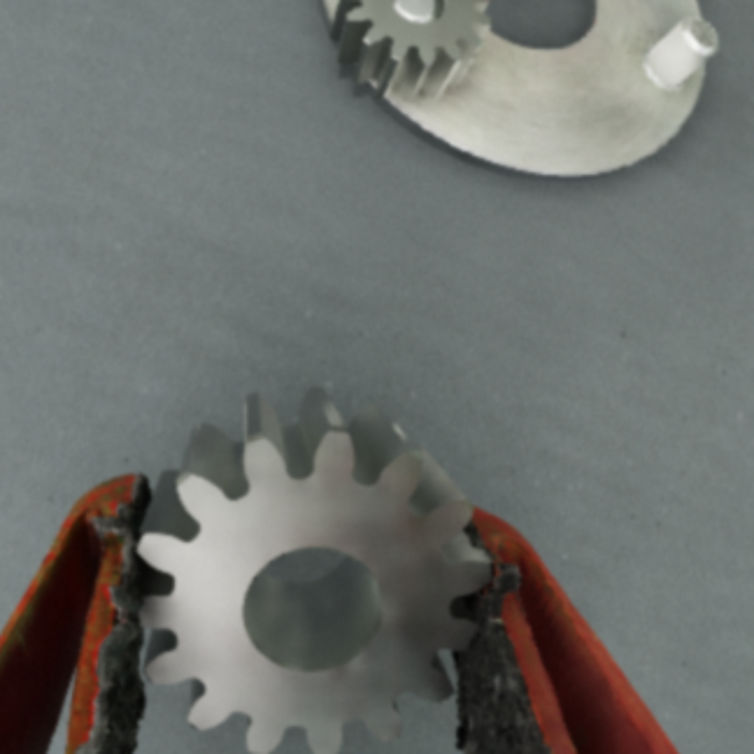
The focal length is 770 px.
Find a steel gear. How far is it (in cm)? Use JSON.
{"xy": [287, 499], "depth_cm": 8.1}
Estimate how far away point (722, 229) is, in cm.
22.3
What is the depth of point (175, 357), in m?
0.212
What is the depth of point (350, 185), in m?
0.215
